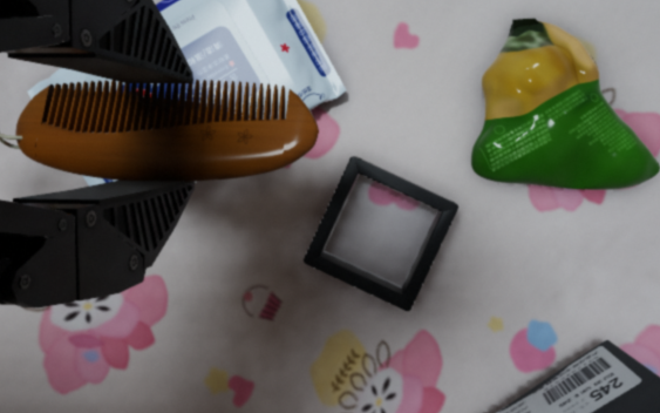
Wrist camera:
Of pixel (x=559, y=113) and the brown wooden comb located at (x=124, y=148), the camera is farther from pixel (x=559, y=113).
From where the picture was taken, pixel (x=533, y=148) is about 27.9 centimetres away.
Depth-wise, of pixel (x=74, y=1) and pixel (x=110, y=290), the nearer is pixel (x=74, y=1).
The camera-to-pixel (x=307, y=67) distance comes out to 29.4 centimetres.
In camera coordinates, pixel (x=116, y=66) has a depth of 15.6 centimetres.
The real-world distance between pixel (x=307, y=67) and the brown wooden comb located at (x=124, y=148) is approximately 13.1 centimetres.
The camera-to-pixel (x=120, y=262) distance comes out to 15.6 centimetres.
